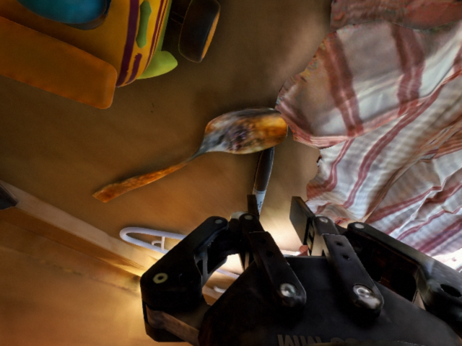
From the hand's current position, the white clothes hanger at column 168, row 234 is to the left.
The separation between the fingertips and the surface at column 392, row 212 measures 11.0 cm.
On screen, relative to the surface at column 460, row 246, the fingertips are higher.
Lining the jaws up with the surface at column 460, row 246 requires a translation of 19.8 cm to the right and 5.5 cm down.
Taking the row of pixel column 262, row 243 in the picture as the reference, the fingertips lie above it.
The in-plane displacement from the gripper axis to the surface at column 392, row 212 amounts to 10.9 cm to the right and 1.0 cm down.
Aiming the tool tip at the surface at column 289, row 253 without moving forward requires 5.0 cm to the right and 12.7 cm down.
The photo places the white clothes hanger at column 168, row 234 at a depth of 26.6 cm.
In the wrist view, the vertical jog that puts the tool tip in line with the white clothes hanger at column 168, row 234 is 7.9 cm down.
